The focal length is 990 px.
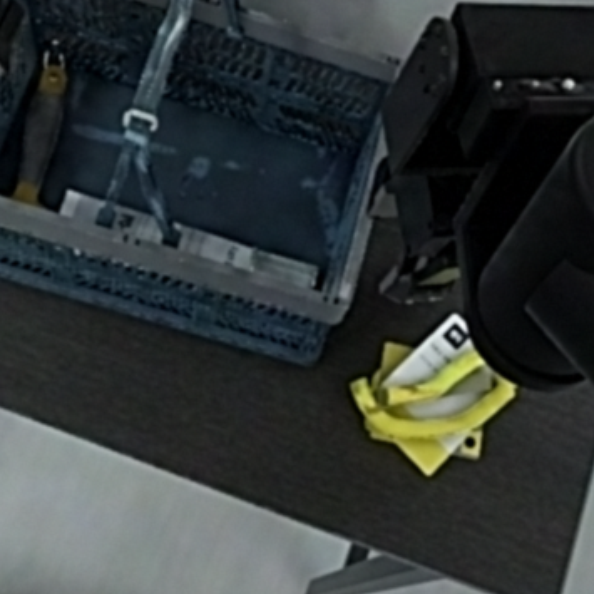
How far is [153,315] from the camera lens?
2.506 feet

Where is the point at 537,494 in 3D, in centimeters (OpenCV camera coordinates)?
(19.5, 16.0, 78.4)

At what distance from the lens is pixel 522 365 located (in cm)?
41.1

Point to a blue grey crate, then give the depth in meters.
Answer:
[285,176], 0.835 meters

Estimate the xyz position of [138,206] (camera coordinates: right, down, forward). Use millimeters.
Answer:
(-128, -72, 807)

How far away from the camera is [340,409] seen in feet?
2.57

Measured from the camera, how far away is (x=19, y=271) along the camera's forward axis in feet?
2.49

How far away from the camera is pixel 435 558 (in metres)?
0.76

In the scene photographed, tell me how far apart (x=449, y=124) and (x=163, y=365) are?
41.7 cm

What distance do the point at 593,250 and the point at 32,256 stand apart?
1.571 ft

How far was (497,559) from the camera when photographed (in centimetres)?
76.2

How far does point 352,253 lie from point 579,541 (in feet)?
3.86

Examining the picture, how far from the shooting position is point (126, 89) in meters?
0.84

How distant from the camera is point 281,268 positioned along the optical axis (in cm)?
76.7
